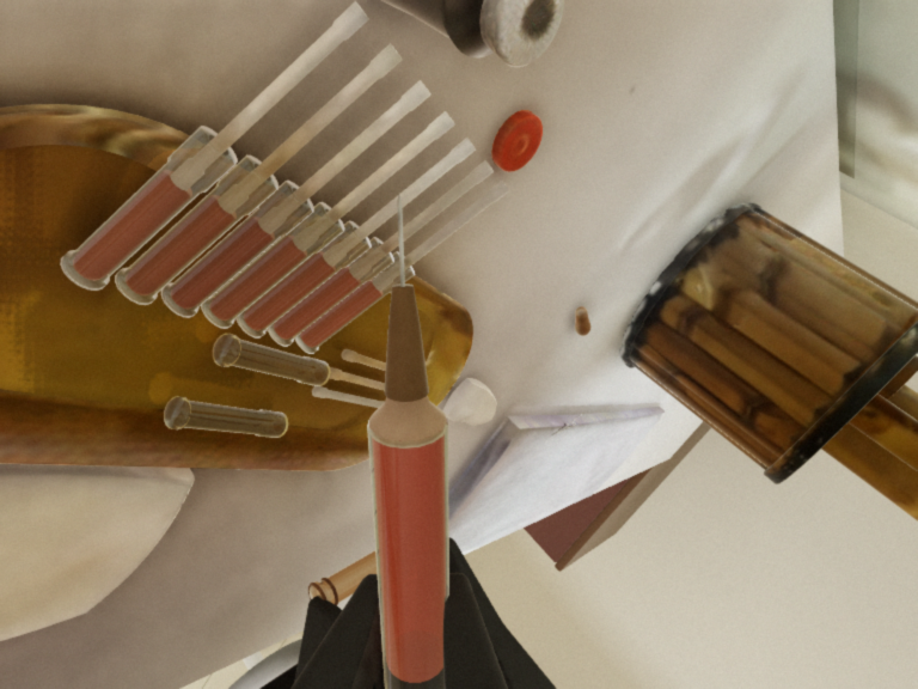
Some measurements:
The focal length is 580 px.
sideways offset of the transparent grey tube near (183, 410) from fingertips: Left by 73 millimetres
end effector centering move for the filled vial near (283, 205): Left by 33 millimetres / up by 50 millimetres
lateral correction for the folded pale lilac towel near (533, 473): Right by 68 millimetres
the folded pale lilac towel depth: 479 millimetres
